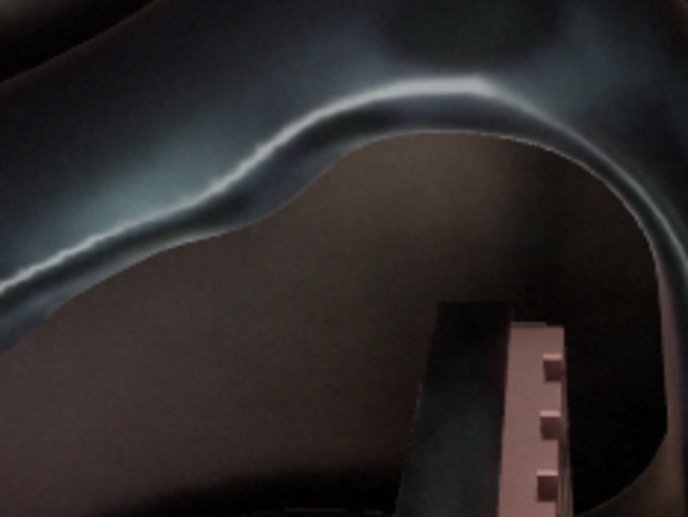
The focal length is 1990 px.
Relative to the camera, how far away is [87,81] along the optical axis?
0.109 meters

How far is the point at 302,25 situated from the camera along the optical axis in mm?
100

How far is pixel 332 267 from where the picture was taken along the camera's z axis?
0.135 meters

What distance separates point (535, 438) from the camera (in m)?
0.108

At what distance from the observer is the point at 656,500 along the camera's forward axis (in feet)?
0.419

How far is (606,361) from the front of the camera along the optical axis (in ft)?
0.450
